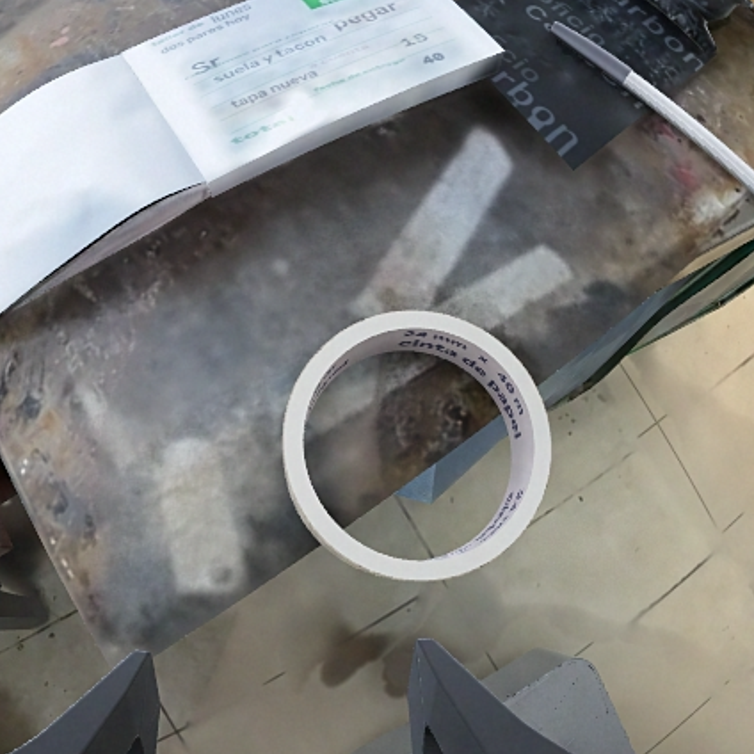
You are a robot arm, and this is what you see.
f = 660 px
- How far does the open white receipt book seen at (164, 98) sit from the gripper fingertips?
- 26.0 centimetres
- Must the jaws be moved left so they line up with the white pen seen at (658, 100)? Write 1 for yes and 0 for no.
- 0
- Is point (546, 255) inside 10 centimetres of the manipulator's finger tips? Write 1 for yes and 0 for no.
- 0
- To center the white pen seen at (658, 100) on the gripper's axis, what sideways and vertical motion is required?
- right: 19.1 centimetres; up: 12.5 centimetres
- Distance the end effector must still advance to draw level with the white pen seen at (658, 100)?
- 24.0 centimetres
